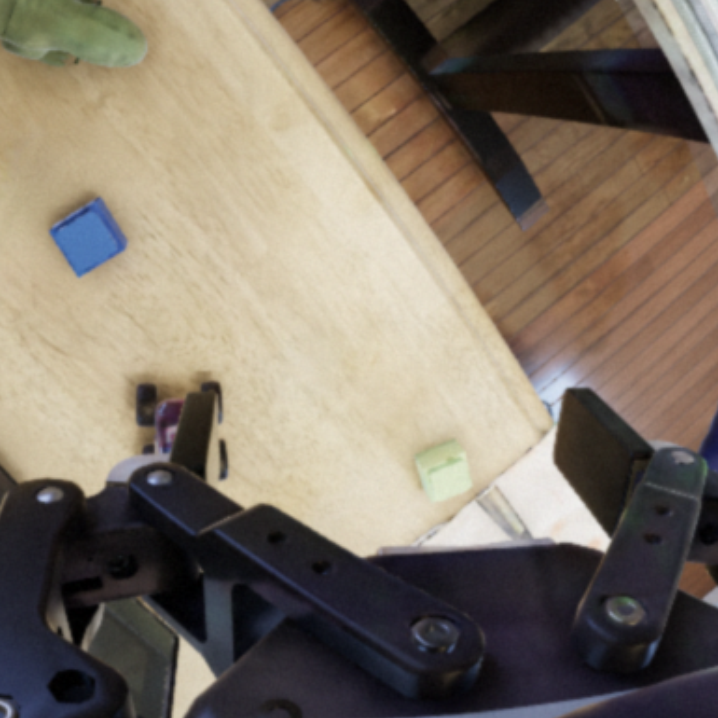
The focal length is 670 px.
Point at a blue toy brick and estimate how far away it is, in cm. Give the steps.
Position in the image: (77, 234)
Edges: (73, 212), (104, 261)
Span in the image = √((104 - 73)² + (261 - 212)²) = 58 px
Actual span ≈ 3.2 cm
Depth = focal length × actual span / span in the image = 670 × 3.2 / 58 = 37.0 cm
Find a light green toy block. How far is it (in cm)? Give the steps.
Position in the image: (444, 472)
Edges: (434, 446), (454, 496)
Span in the image = √((454 - 434)² + (496 - 446)²) = 54 px
Actual span ≈ 3.8 cm
Depth = focal length × actual span / span in the image = 670 × 3.8 / 54 = 47.1 cm
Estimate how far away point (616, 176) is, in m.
1.37
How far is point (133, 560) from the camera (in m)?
0.11
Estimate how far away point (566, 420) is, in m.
0.16
